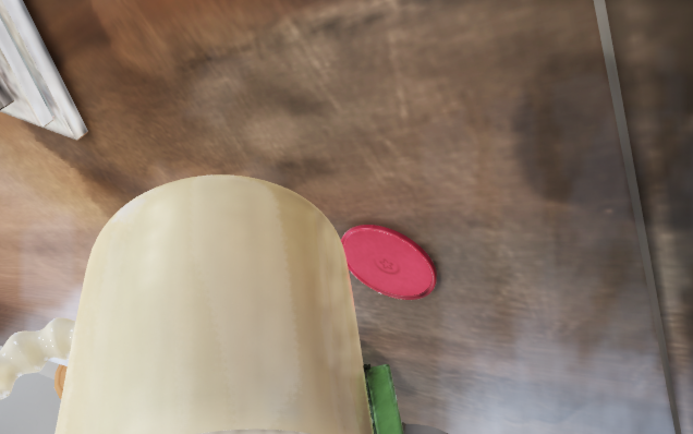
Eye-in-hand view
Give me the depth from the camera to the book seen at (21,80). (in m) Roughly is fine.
0.45 meters
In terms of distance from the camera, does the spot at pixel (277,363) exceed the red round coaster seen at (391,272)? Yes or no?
No
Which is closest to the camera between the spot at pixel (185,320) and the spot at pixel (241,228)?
The spot at pixel (185,320)
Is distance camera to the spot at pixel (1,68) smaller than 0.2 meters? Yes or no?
No
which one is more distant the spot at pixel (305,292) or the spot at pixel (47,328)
The spot at pixel (47,328)
